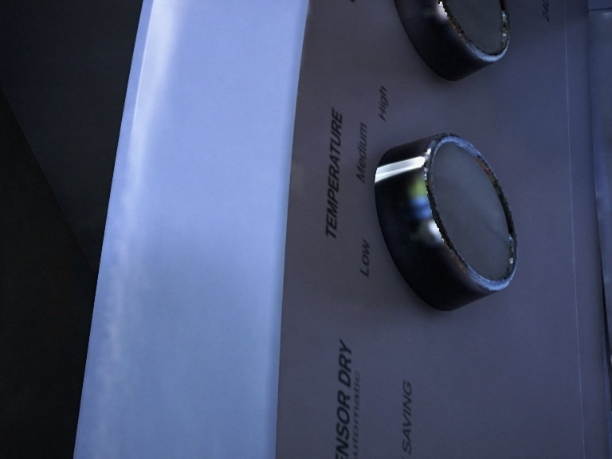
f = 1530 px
Is the dryer knob at (x=452, y=202) nearer than 100 cm to the camera or not? (yes/no) Yes.
Who is nearer to the camera, the spot at (x=480, y=304) or the spot at (x=133, y=235)? The spot at (x=133, y=235).
What depth does the camera see the spot at (x=377, y=95) at? Measure in cm. 45.6 cm.
Length of the straight line joining the spot at (x=484, y=151) and the dryer knob at (x=452, y=202)? Measure in cm. 7.2 cm.
Estimate how far from the lens the spot at (x=377, y=276) is. Measure in cm. 42.3 cm.
From where this photo was taken, how far away is the spot at (x=498, y=265)? Measure in cm. 44.8 cm.
Identify whichever of the spot at (x=136, y=109) and the spot at (x=484, y=151) lies farther from the camera. The spot at (x=484, y=151).
